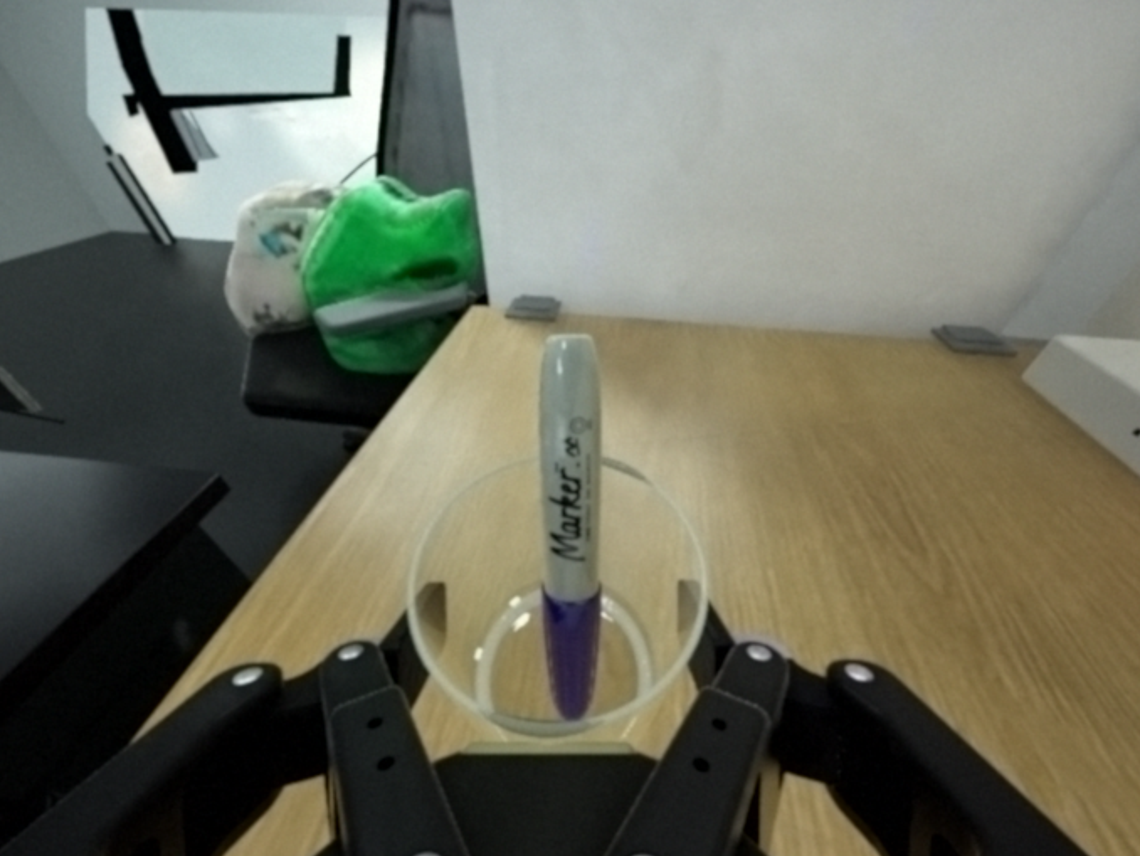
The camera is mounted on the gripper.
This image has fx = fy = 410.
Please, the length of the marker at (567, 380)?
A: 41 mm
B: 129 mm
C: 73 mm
B
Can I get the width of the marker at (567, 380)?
19 mm
